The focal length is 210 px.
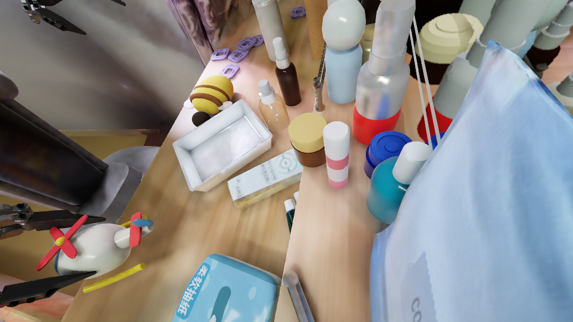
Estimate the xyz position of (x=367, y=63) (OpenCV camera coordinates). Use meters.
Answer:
(0.058, -0.070, 0.148)

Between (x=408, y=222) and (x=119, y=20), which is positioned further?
(x=119, y=20)

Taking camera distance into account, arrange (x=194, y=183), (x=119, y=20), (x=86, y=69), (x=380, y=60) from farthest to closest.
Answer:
(x=86, y=69)
(x=119, y=20)
(x=194, y=183)
(x=380, y=60)

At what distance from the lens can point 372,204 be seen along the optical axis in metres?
0.147

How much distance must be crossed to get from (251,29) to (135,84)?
0.843m

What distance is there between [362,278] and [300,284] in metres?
0.044

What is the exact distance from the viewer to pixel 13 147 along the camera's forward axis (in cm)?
51.5

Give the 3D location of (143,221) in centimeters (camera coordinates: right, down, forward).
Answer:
(-15.6, 6.6, 22.7)

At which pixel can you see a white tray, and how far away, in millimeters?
[238, 135], 376 millimeters

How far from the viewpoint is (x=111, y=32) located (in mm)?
827

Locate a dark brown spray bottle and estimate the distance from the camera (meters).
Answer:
[283, 77], 0.329 meters

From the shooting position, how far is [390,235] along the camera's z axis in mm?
114

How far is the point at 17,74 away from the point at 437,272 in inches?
77.90

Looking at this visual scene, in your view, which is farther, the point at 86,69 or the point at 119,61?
the point at 86,69

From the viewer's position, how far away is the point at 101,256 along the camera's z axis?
216 mm

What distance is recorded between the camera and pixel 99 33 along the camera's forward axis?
84.1 centimetres

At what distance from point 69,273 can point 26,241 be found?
1.769 m

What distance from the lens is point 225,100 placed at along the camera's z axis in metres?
0.398

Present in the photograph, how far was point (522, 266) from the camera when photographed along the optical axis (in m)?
0.040

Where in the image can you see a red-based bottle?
[384, 79]
